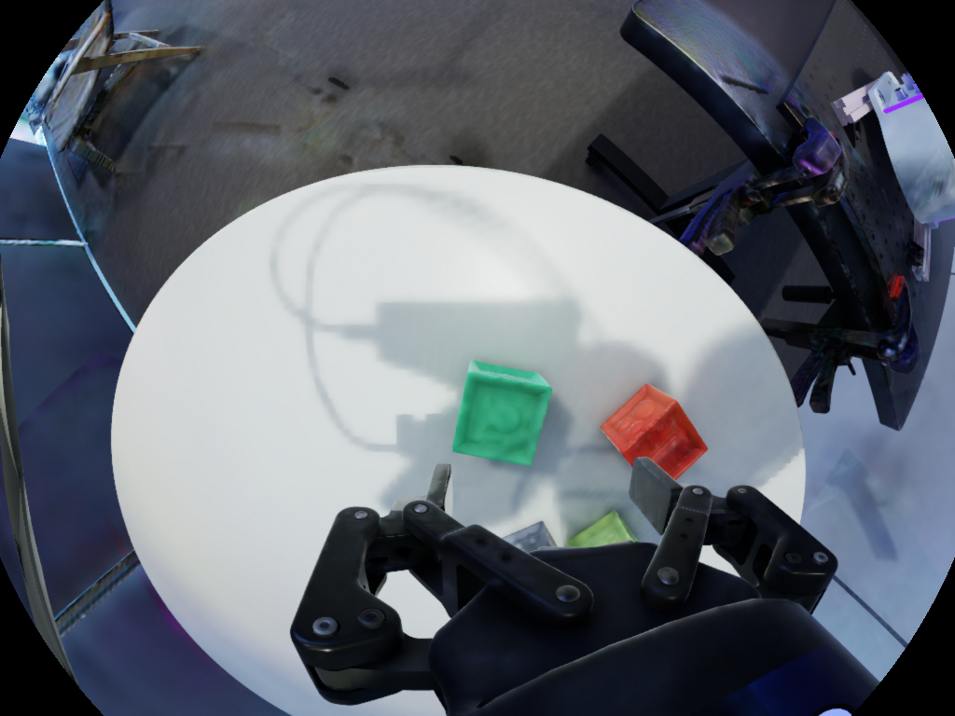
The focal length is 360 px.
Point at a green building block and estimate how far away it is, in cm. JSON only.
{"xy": [483, 426], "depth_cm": 22.4}
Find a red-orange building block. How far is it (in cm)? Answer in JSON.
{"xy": [641, 433], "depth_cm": 22.1}
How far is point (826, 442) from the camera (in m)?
0.80
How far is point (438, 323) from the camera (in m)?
0.26
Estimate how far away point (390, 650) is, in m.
0.06
